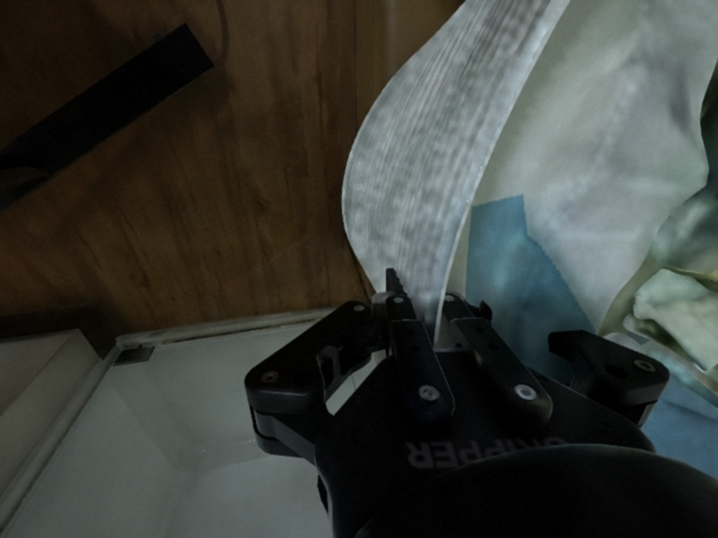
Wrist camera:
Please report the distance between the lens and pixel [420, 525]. 38 mm
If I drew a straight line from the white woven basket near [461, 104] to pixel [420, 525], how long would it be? 121 mm
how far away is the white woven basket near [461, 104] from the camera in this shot 105 mm
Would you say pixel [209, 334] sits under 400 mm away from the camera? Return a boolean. false
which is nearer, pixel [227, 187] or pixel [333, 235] pixel [227, 187]
